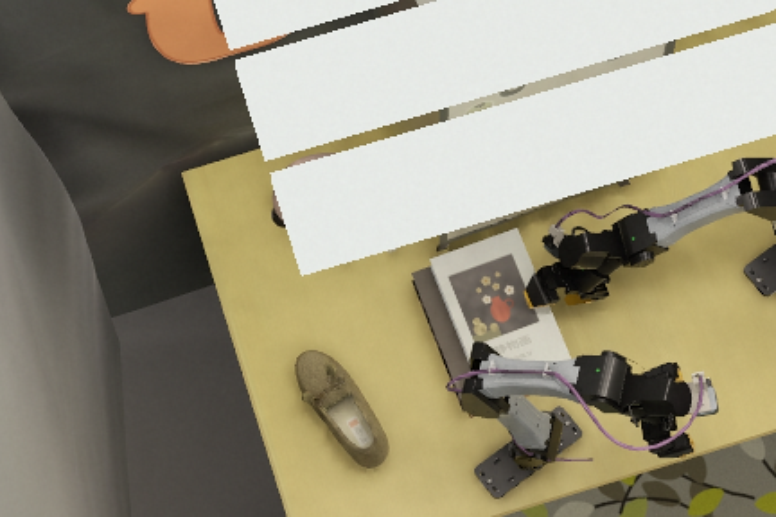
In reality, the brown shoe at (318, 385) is 0.09 m wide.
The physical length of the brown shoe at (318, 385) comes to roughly 0.25 m.
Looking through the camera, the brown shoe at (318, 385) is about 4.39 m away.
